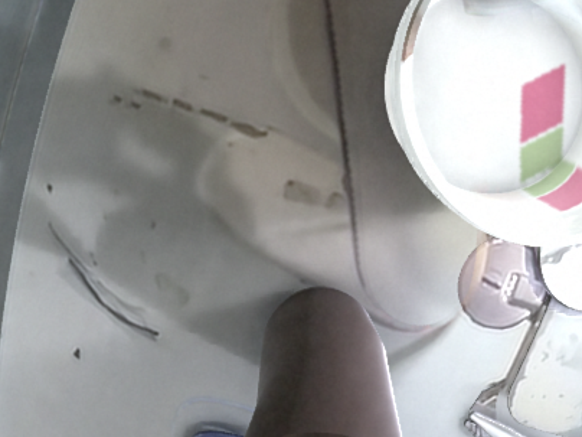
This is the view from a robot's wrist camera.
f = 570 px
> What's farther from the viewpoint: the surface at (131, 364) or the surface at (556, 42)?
I'd go with the surface at (131, 364).
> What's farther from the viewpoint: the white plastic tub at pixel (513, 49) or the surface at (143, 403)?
I'd go with the surface at (143, 403).
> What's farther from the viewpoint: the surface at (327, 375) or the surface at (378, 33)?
I'd go with the surface at (378, 33).
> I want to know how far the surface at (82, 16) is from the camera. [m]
I'd estimate 0.220 metres.
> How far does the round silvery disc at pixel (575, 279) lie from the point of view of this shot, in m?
That's 0.225 metres.
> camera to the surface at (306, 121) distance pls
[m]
I'd estimate 0.225 metres.
